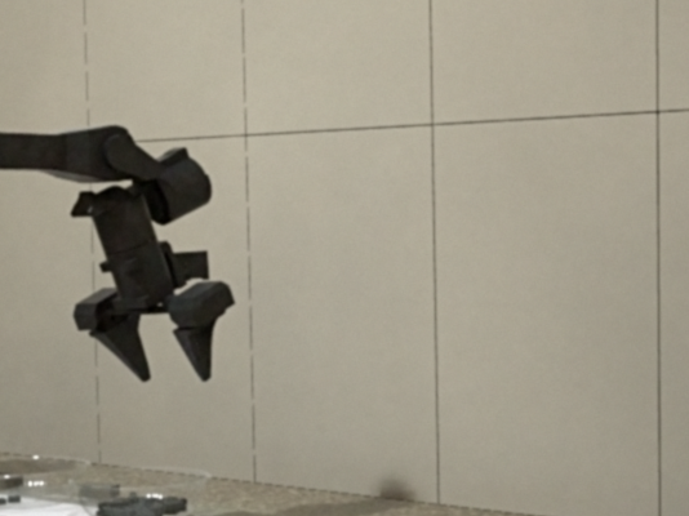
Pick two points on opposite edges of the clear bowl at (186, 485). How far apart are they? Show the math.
Physical size ≈ 14.4 cm
Edges: (77, 495), (202, 495)
Apparent size = 202 - 77 = 125 px
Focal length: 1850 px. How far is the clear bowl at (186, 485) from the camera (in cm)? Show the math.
Distance from the camera = focal length · physical size / apparent size = 1850 · 14.4 / 125 = 213.1 cm
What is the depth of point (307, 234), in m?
2.308
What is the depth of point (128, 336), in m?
1.958
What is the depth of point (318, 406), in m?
2.321
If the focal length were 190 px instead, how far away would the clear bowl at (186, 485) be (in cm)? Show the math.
Distance from the camera = focal length · physical size / apparent size = 190 · 14.4 / 125 = 21.9 cm
